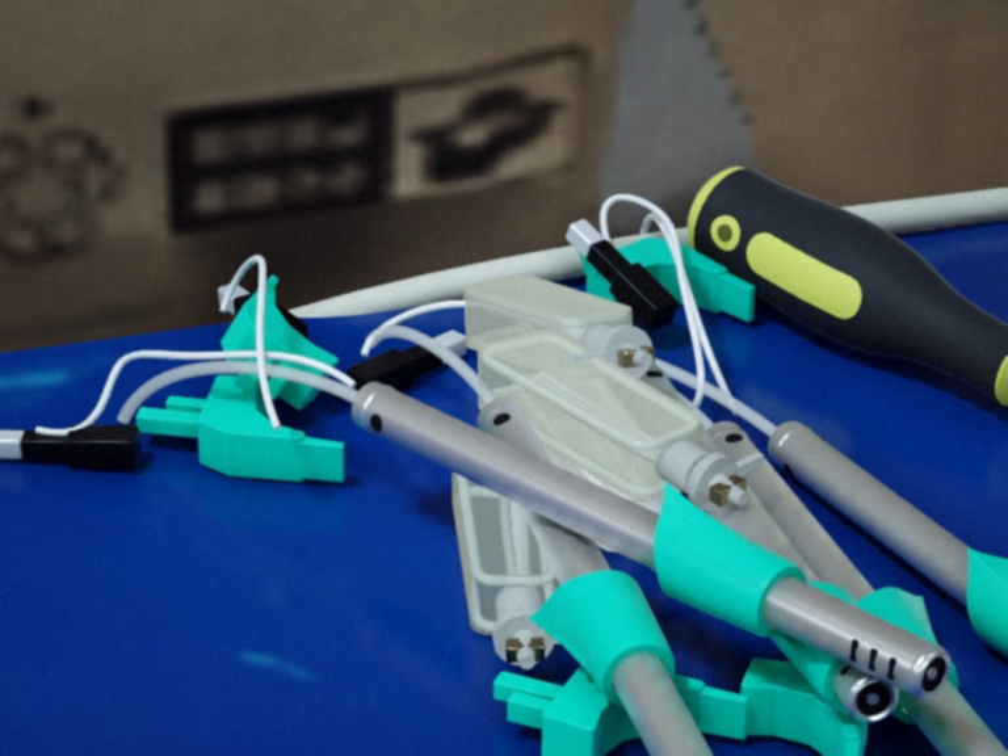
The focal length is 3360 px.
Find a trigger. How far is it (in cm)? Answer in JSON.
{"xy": [235, 427], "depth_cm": 61.6}
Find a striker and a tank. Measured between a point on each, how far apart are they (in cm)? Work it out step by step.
Striker: at (659, 303), depth ≈ 65.5 cm
Tank: at (599, 394), depth ≈ 59.8 cm
Difference in the image plane ≈ 2.2 cm
Depth difference = 65.5 - 59.8 = 5.7 cm
Distance = √(difference in the image plane² + depth difference²) = √(2.2² + 5.7²) = 6.1 cm
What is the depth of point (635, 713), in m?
0.527
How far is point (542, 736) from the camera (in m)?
0.542
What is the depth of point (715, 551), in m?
0.538
